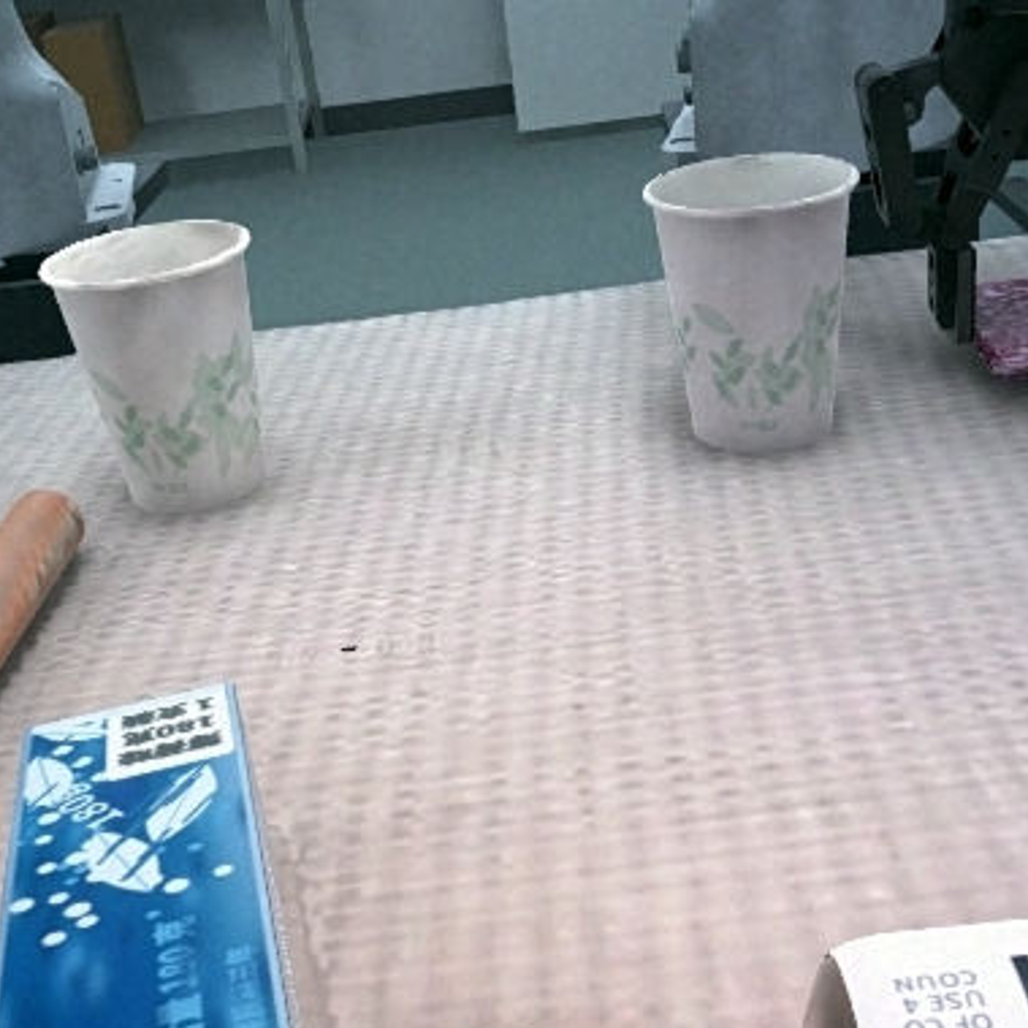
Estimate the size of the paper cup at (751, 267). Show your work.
True size ≈ 10.6 cm
Edge pixels: (751, 155), (751, 449)
Size in pixels = 449 − 155 = 294 px
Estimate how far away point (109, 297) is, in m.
0.519
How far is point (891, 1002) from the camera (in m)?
0.226
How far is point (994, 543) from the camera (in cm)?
47.5
